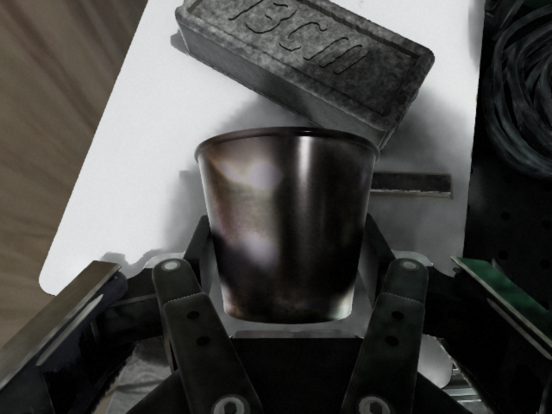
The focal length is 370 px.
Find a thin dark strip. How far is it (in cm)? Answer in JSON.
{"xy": [429, 182], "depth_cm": 18.3}
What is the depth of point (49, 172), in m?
0.436
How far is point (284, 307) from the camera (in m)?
0.117
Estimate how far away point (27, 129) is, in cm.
38.4
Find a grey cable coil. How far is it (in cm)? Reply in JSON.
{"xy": [537, 113], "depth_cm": 23.1}
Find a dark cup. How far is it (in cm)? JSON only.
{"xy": [299, 194], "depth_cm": 11.5}
